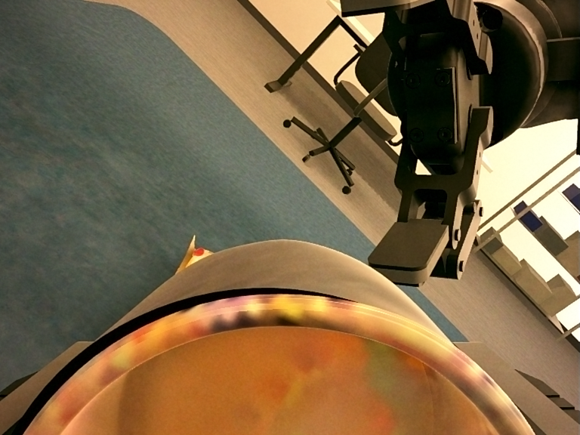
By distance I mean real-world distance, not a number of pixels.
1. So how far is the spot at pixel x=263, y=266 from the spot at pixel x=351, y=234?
69.6 cm
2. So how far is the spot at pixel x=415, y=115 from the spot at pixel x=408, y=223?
4.6 cm
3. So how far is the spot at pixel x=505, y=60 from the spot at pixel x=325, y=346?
21.8 cm
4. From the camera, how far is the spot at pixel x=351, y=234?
75.4 cm
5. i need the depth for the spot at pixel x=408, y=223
23.2 cm
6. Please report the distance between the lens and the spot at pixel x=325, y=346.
8.8 cm
